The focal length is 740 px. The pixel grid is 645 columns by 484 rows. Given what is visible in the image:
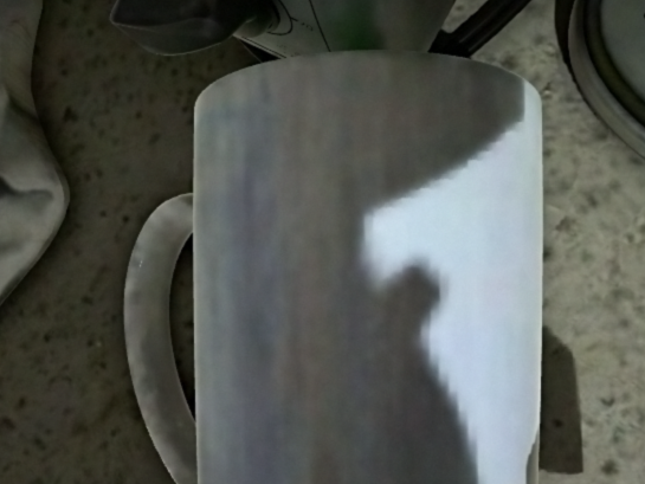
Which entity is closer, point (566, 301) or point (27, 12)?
point (566, 301)

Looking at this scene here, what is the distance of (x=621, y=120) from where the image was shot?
206mm

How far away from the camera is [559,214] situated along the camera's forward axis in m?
0.216

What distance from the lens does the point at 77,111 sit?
0.254 meters

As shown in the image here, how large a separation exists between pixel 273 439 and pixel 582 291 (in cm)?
11.0

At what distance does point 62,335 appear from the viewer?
0.241 m

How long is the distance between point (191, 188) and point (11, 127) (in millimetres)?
61

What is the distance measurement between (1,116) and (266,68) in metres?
0.126

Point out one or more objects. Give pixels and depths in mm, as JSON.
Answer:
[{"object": "white mug", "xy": [317, 308], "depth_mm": 143}]

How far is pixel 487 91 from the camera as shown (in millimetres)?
152

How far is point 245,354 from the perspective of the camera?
149 mm

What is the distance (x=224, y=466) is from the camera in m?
0.152

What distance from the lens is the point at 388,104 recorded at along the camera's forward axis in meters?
0.145

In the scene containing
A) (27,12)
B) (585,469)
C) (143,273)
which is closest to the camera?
(585,469)

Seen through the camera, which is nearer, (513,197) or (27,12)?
(513,197)

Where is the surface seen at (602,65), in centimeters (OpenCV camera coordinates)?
(7.6, -4.8, 20.4)

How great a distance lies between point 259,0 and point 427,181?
2.10 inches

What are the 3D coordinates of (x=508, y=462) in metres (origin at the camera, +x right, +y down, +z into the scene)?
(0.037, 0.044, 0.149)
